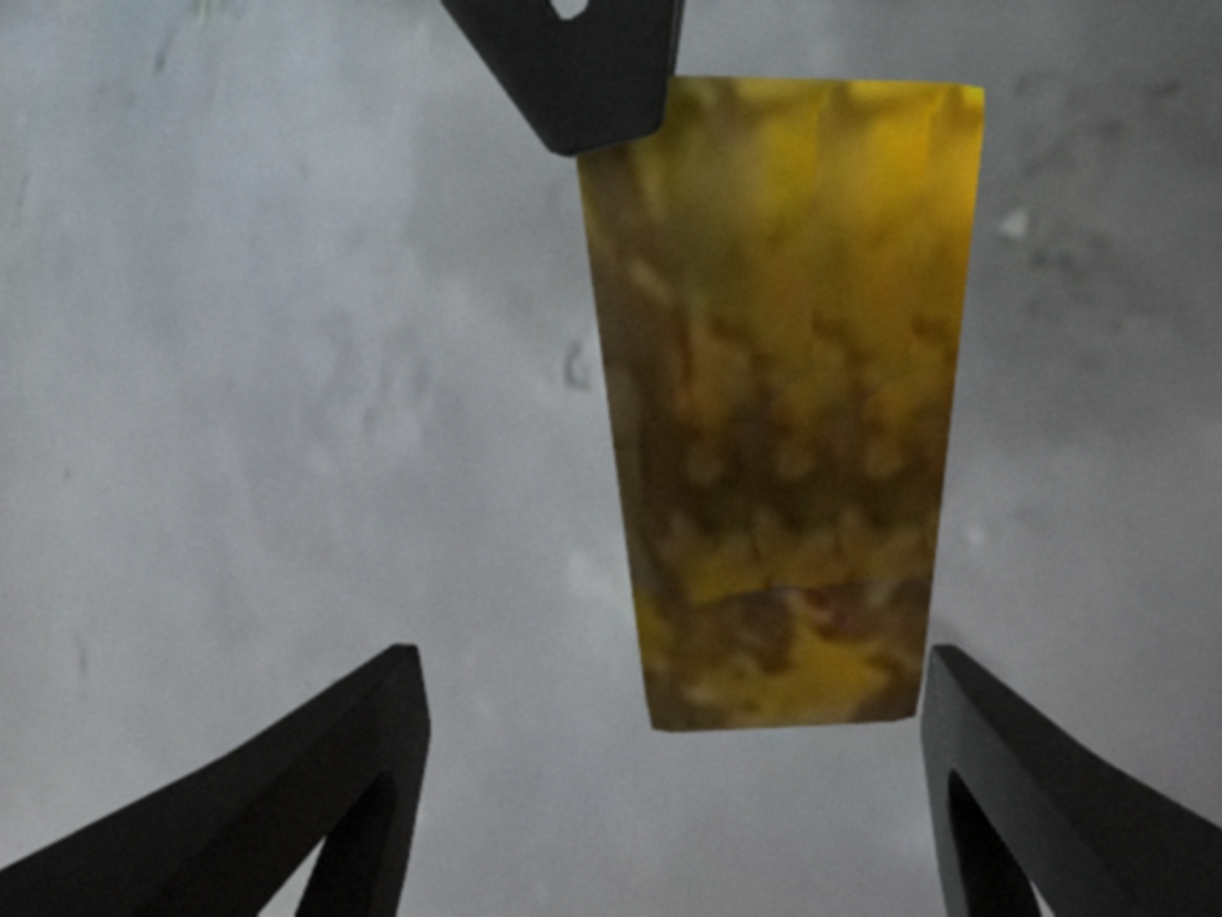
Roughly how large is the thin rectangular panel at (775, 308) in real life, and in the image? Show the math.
Actual size: about 8.6 cm
Opposite edges: (765, 727), (781, 78)
Size in the image = sqrt((781 - 765)^2 + (727 - 78)^2) = 649 px
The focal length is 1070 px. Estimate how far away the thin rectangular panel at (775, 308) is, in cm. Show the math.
Distance = focal length * actual size / size in the image = 1070 * 8.6 / 649 = 14.2 cm
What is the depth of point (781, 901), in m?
0.34
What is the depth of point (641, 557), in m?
0.15
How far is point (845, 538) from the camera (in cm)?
14.3
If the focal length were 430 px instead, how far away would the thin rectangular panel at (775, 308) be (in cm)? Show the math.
Distance = focal length * actual size / size in the image = 430 * 8.6 / 649 = 5.7 cm
